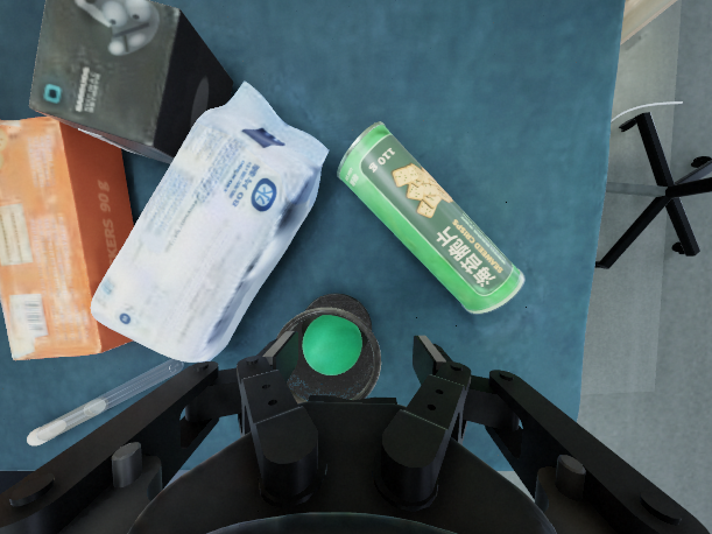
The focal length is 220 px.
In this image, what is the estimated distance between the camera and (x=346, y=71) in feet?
0.83

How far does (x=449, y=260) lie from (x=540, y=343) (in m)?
0.18

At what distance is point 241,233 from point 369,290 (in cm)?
14.8

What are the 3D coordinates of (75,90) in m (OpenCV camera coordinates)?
(-0.222, -0.138, 0.185)

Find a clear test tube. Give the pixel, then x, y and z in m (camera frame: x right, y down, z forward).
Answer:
[149,377], at (-0.236, 0.129, 0.257)

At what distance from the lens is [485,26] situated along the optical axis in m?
0.25

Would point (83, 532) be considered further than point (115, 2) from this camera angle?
No

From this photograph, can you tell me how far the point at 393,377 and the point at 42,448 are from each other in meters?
0.46

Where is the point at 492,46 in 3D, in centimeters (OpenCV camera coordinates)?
(15.0, -23.9, 24.8)

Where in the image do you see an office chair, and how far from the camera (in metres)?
[672, 190], 0.820 metres

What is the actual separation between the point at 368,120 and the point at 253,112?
0.391ft

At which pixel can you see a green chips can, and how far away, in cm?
(467, 268), 20.0 cm

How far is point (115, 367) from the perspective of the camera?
0.28 metres

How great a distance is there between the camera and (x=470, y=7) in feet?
0.81

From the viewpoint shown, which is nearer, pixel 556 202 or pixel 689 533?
pixel 689 533

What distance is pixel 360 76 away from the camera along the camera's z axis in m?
0.25

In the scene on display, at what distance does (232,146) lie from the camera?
0.606 ft

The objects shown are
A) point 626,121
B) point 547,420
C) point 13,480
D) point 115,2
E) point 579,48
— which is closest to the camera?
point 547,420

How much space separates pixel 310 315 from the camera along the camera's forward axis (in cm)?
18.0

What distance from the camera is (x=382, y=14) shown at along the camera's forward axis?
0.813 feet
